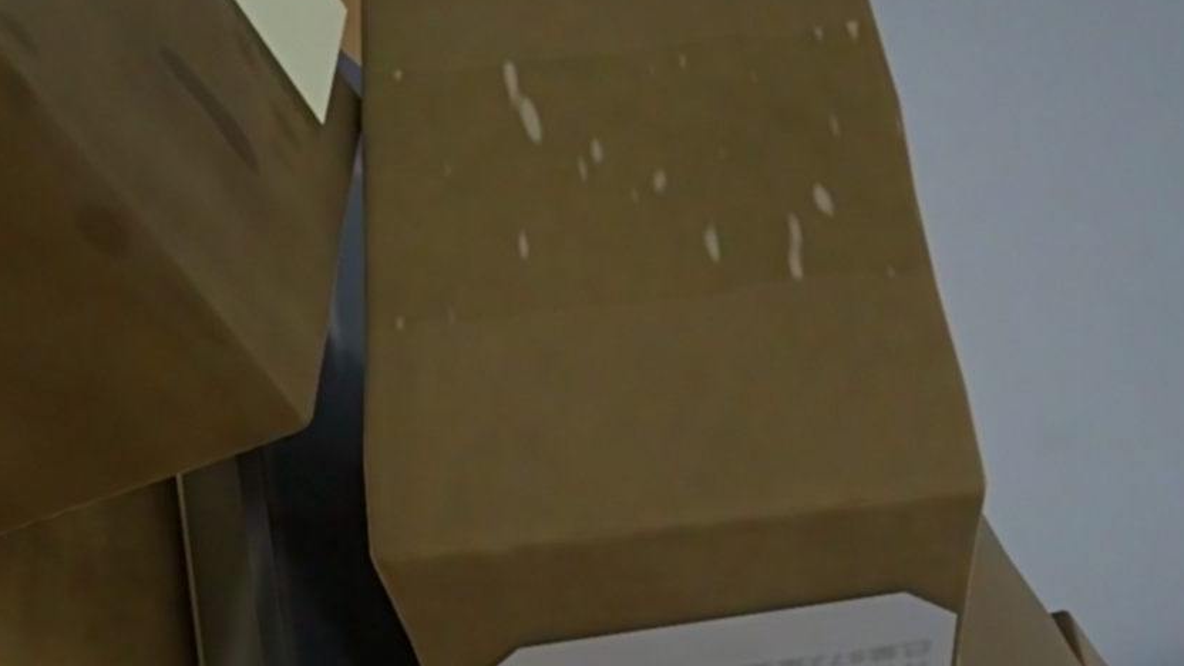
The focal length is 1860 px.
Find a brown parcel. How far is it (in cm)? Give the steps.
Pixel: (639, 238)
Endpoints: (364, 460), (967, 390)
Apparent size = sqrt((967 - 364)^2 + (460 - 390)^2) = 607 px
True size ≈ 7.7 cm
Depth = focal length * true size / apparent size = 1860 * 7.7 / 607 = 23.6 cm
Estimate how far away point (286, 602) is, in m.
0.33
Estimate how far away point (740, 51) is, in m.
0.27
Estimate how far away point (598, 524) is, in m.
0.23
